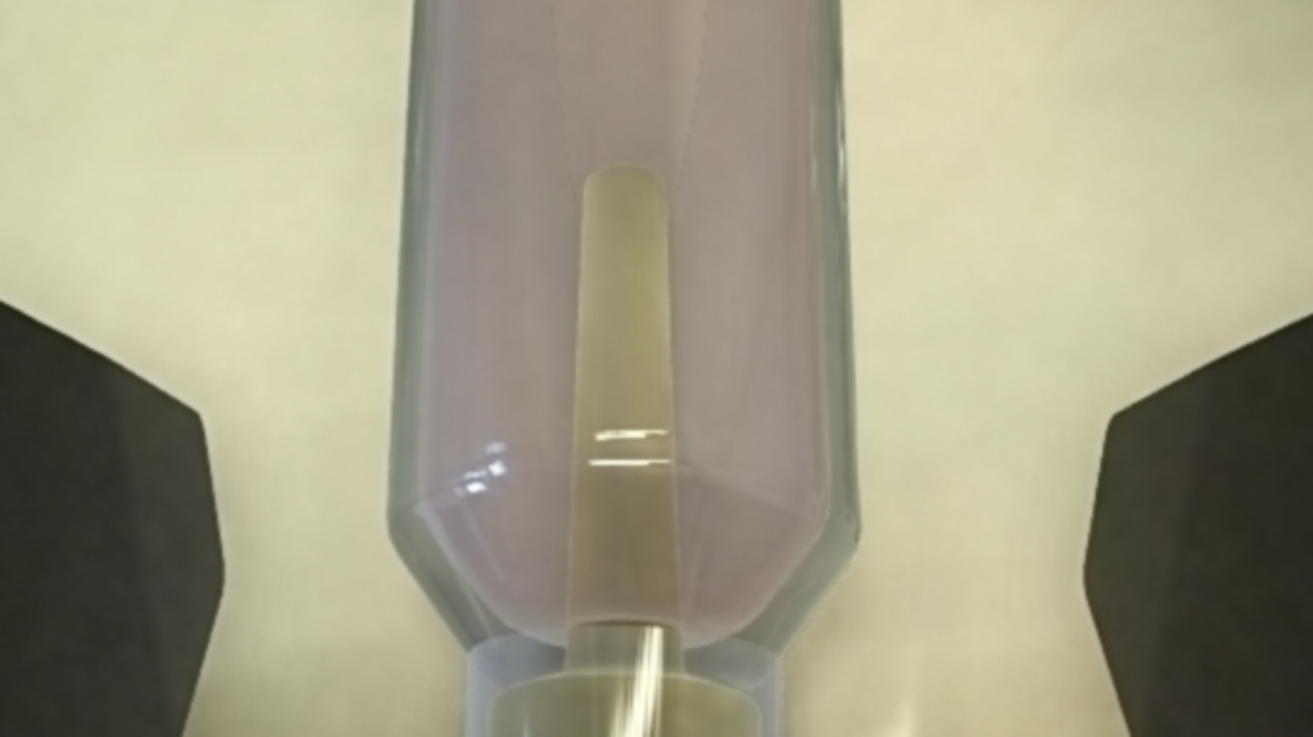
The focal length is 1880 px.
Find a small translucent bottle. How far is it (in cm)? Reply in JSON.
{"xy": [681, 349], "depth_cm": 11.7}
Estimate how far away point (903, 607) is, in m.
0.146
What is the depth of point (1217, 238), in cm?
15.5
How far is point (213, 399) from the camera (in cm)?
14.8
